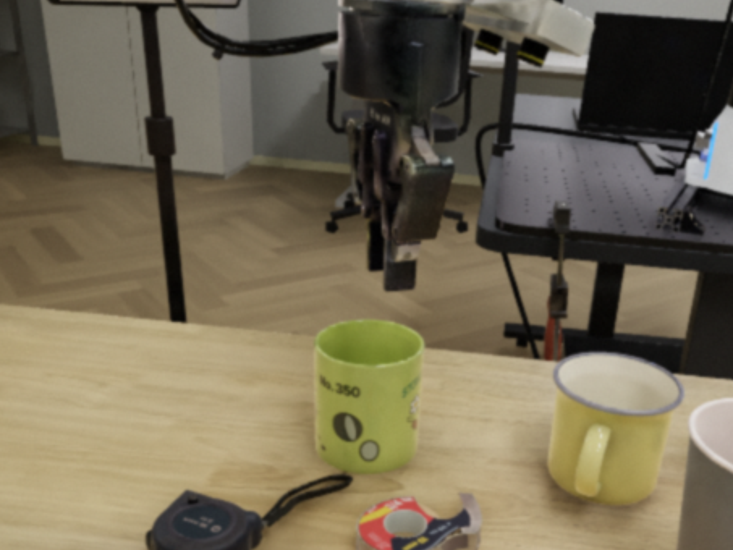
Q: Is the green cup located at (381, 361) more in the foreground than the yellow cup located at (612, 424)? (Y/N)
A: N.
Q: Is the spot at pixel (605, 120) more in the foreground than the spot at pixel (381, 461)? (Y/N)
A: N.
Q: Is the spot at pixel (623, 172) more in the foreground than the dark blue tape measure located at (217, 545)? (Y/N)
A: N.
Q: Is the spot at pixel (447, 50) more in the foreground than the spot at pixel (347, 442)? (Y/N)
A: Y.
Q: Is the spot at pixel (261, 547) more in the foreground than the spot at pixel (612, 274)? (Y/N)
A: Y.
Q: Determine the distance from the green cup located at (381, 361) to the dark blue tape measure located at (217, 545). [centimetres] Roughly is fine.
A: 23
